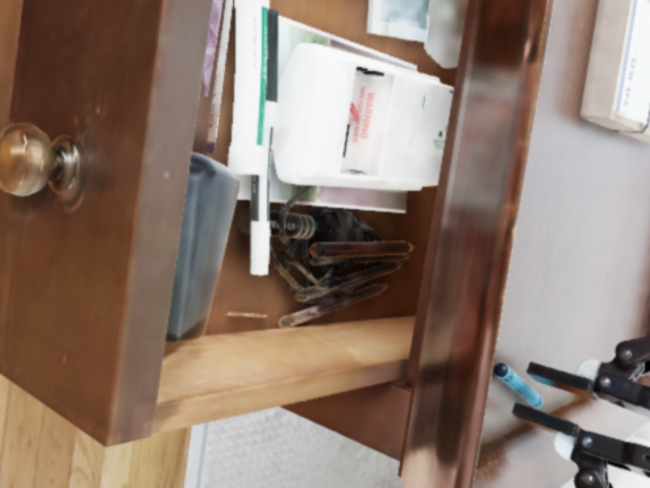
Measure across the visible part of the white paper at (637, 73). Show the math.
Physical size ≈ 7.1 cm
Edges: (630, 118), (649, 2)
Size in the image = √((649 − 630)² + (118 − 2)²) = 118 px
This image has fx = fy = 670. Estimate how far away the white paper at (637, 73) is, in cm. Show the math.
Depth = focal length × physical size ÷ size in the image = 670 × 7.1 ÷ 118 = 40.3 cm
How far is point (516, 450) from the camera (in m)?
0.393
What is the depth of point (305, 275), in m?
0.396
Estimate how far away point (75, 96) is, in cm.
25.6
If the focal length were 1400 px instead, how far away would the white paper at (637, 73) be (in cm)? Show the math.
Depth = focal length × physical size ÷ size in the image = 1400 × 7.1 ÷ 118 = 84.2 cm
